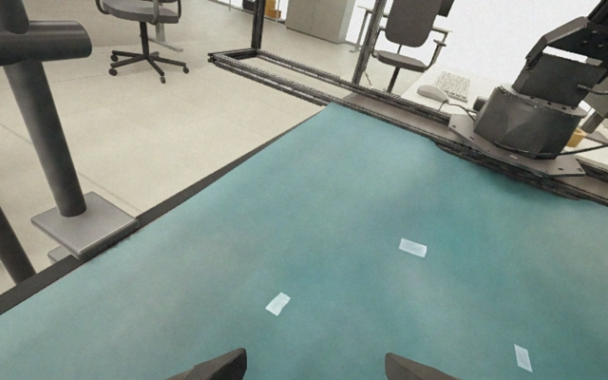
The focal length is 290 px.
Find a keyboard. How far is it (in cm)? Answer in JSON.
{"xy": [453, 90], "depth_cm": 95.3}
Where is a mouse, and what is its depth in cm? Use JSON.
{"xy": [427, 93], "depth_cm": 85.0}
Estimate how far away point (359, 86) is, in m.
0.678
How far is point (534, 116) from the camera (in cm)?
41.6
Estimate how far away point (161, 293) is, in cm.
20.2
